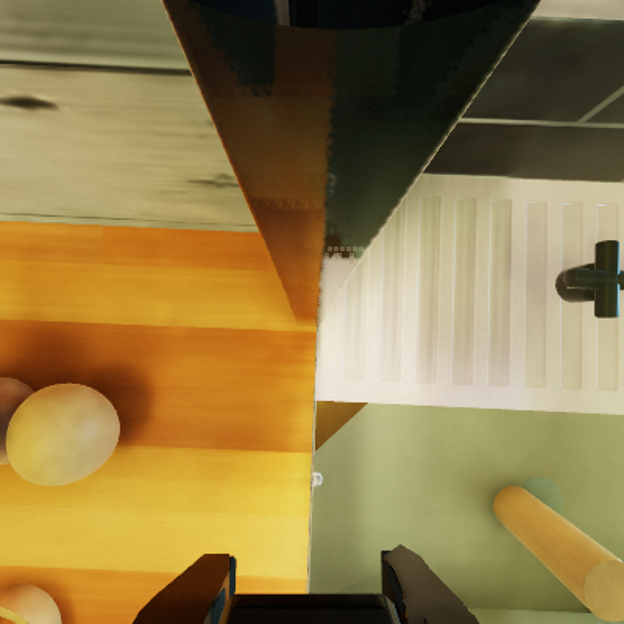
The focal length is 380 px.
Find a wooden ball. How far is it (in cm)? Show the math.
Pixel: (66, 445)
Edges: (25, 399), (95, 469)
Size in the image = √((95 - 25)² + (469 - 399)²) = 99 px
True size ≈ 4.1 cm
Depth = focal length · true size / size in the image = 380 · 4.1 / 99 = 15.7 cm
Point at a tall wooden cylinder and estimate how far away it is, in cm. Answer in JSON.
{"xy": [606, 579], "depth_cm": 18.7}
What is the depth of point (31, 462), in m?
0.14
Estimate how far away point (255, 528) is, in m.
0.18
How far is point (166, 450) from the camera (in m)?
0.19
